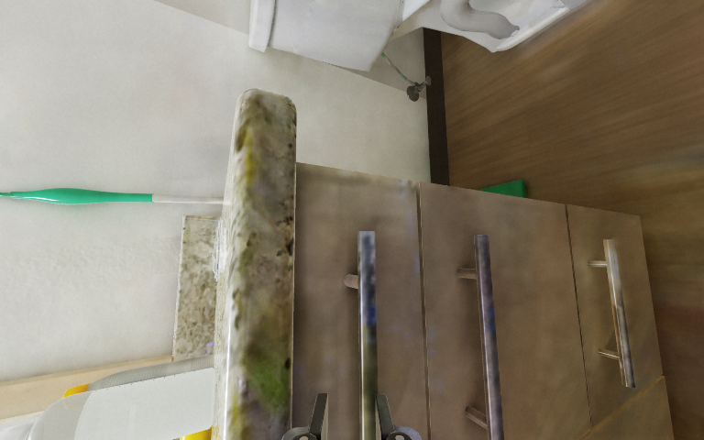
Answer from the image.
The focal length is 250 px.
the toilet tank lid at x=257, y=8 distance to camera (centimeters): 58
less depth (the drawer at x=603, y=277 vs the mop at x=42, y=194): drawer
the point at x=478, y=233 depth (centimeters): 27
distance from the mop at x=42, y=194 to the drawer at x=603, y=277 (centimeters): 99
